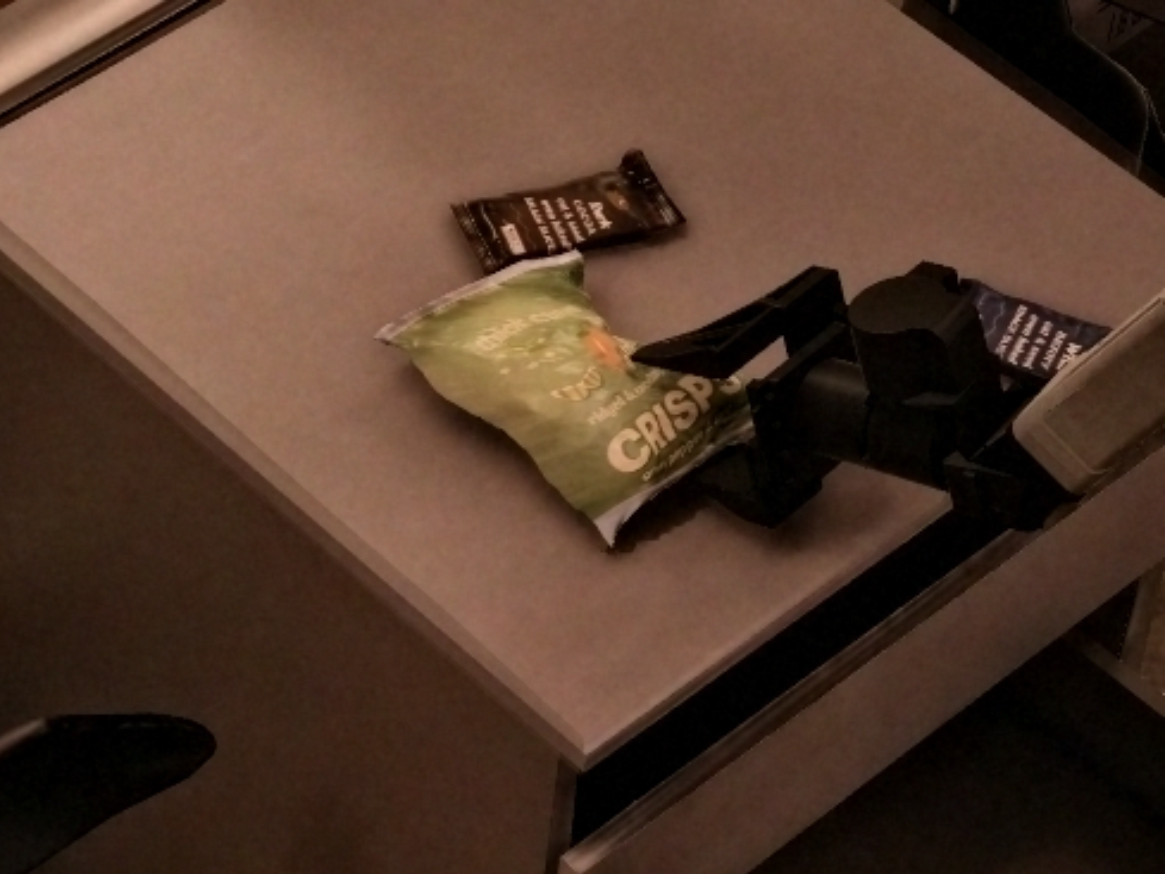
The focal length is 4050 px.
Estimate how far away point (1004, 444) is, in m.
2.250
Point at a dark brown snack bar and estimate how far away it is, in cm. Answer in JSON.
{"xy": [611, 220], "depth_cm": 258.4}
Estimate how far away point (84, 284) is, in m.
2.553
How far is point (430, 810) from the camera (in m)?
2.501
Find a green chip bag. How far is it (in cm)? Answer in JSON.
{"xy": [513, 367], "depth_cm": 244.1}
